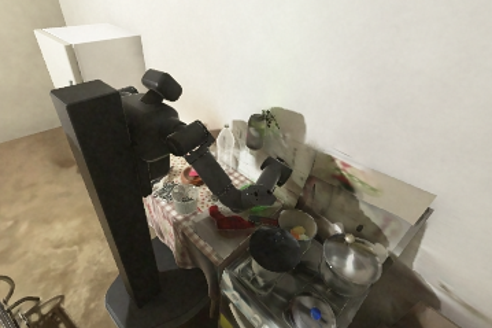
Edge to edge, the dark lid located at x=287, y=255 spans 21 cm.
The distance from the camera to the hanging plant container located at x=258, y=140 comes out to 137 cm.
